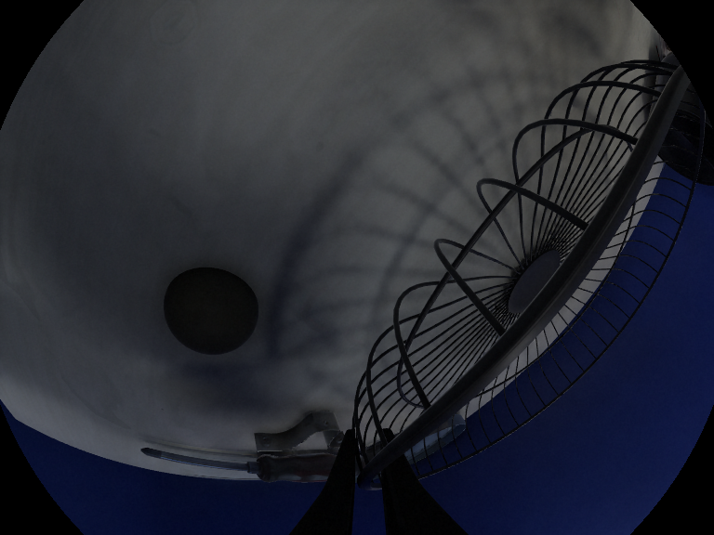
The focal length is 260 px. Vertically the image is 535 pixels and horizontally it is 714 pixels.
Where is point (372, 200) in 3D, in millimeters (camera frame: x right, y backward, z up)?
(5, -86, 22)

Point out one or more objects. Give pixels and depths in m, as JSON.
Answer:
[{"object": "bent metal bracket", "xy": [284, 442], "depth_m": 0.155}]

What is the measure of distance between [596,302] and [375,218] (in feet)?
1.28

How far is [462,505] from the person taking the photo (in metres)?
0.27

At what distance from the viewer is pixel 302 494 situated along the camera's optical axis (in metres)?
0.26

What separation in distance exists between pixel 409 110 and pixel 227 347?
9.9 cm

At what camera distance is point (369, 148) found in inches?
2.96

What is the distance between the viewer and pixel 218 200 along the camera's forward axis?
2.68 inches

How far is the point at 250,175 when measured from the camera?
68 millimetres

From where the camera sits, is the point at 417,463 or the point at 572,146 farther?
the point at 417,463

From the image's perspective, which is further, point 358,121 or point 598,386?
point 598,386

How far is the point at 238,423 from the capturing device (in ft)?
0.46

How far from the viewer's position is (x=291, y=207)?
0.08 m

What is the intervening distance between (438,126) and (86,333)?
6.54 inches

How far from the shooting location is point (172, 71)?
0.04 m

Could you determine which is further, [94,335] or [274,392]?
[274,392]

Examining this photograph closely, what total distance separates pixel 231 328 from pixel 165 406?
100 millimetres

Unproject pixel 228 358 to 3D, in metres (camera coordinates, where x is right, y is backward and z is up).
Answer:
(-0.058, -0.105, -0.041)
